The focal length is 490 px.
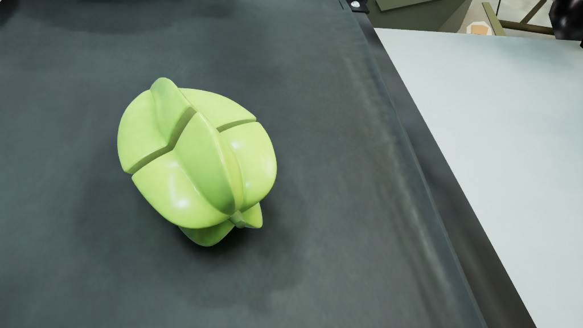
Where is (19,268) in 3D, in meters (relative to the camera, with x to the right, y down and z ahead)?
(-0.091, 0.035, 0.164)

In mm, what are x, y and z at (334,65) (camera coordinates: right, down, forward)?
(25, -56, 281)

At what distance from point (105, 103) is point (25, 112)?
3.3cm

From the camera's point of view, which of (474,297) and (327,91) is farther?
(327,91)

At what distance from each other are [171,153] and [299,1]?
0.201m

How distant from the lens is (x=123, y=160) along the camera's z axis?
0.555ft

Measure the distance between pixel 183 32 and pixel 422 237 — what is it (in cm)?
17.6

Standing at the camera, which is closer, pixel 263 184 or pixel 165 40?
pixel 263 184

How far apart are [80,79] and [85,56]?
2.0 centimetres

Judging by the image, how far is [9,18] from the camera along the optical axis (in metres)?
0.266

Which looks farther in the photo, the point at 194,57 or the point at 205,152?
the point at 194,57

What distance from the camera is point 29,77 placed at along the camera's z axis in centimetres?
23.4

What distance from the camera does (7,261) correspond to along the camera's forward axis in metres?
0.165

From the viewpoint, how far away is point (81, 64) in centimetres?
24.7

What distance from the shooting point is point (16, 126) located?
209mm

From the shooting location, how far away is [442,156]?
24.0cm

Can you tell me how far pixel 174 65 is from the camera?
258 mm
